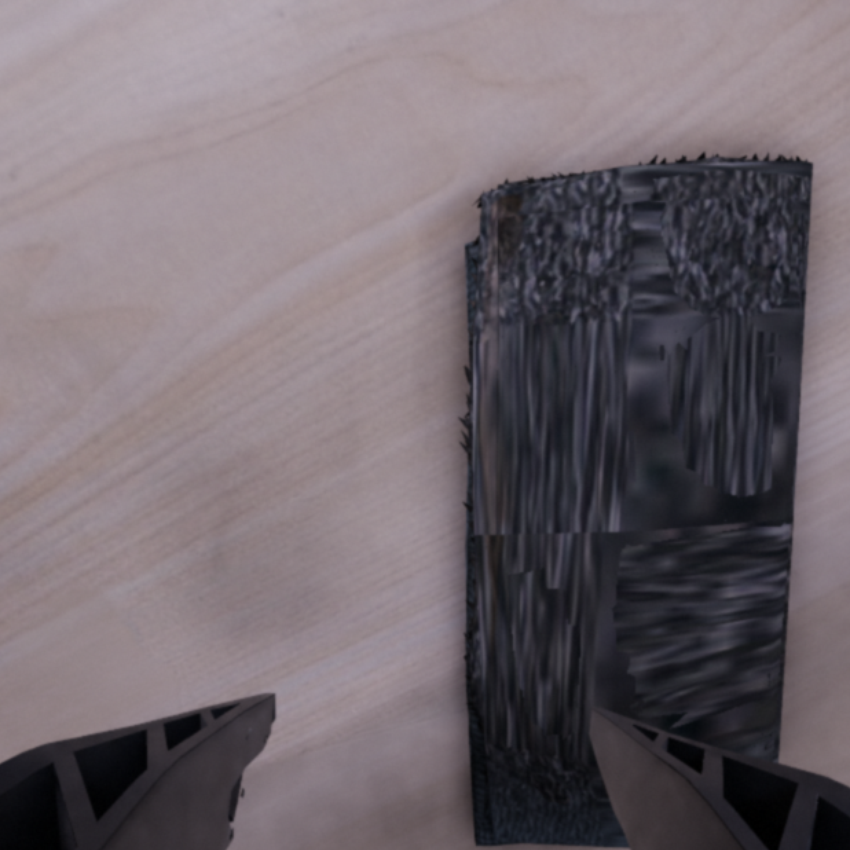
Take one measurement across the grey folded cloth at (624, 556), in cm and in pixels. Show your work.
Physical size ≈ 15.2 cm
Opposite edges: (613, 847), (640, 162)
Size in the image = √((640 - 613)² + (847 - 162)²) = 686 px
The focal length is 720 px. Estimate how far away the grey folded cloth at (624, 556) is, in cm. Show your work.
Distance from the camera = focal length × physical size / size in the image = 720 × 15.2 / 686 = 16.0 cm
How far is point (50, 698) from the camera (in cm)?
17.6
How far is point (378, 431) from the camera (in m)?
0.164
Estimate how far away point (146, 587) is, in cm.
17.1
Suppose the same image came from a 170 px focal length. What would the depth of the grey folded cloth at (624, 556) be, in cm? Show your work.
Distance from the camera = focal length × physical size / size in the image = 170 × 15.2 / 686 = 3.8 cm
